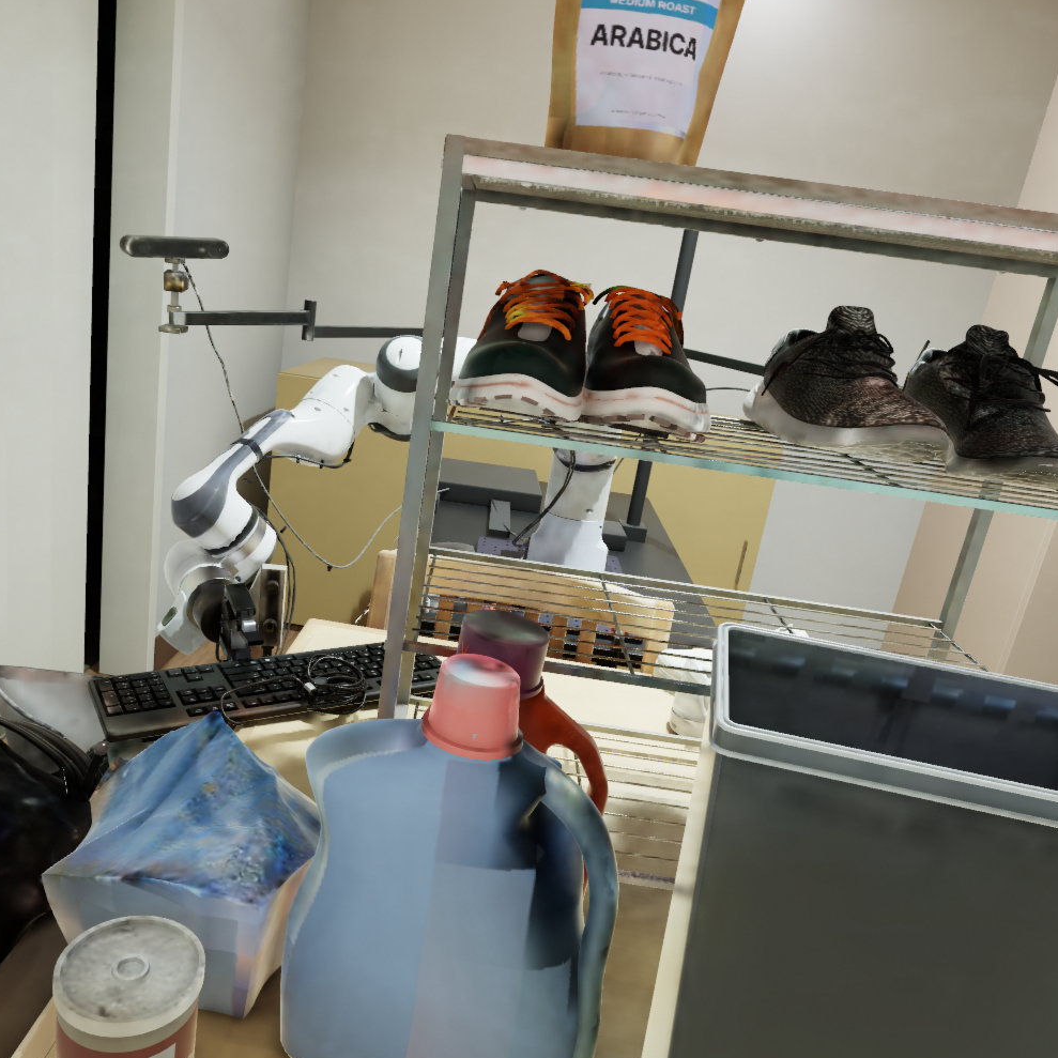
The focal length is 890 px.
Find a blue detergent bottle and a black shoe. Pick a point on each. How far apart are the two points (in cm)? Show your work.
Blue detergent bottle: at (402, 925), depth ~ 56.5 cm
Black shoe: at (626, 348), depth ~ 79.3 cm
Difference across the image ~ 45.6 cm
Depth difference = 79.3 - 56.5 = 22.8 cm
Straight-line distance = sqrt(difference across the image**2 + depth difference**2) = sqrt(45.6**2 + 22.8**2) = 51.0 cm
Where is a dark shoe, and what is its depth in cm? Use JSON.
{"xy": [987, 418], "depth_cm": 78.6}
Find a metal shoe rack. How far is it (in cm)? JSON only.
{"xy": [536, 182], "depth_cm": 65.9}
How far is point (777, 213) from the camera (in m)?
0.65
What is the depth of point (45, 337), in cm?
215.4
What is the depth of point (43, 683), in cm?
108.5
